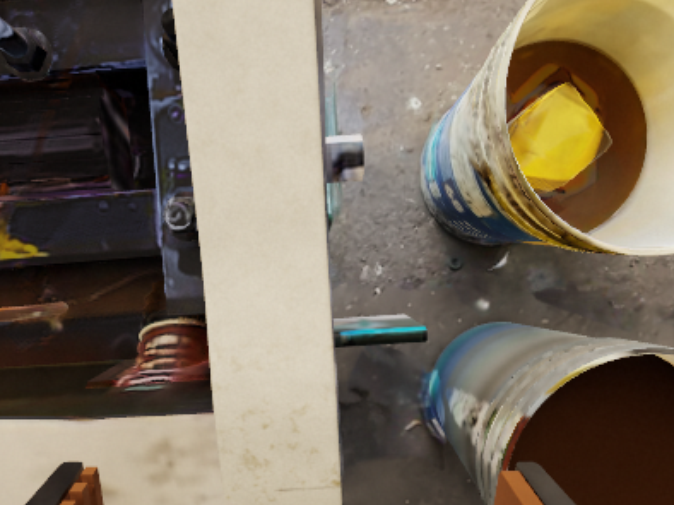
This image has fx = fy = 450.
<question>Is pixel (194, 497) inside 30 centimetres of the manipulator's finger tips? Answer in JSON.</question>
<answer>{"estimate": true}</answer>
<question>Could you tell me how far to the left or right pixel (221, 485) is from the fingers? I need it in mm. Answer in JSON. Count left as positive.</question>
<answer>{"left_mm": 29}</answer>
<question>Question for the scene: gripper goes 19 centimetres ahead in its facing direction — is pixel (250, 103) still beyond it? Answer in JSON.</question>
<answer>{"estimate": false}</answer>
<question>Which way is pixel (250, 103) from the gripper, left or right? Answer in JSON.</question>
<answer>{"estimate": "left"}</answer>
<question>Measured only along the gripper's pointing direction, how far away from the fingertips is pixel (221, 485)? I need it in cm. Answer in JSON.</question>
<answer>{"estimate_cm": 8}</answer>
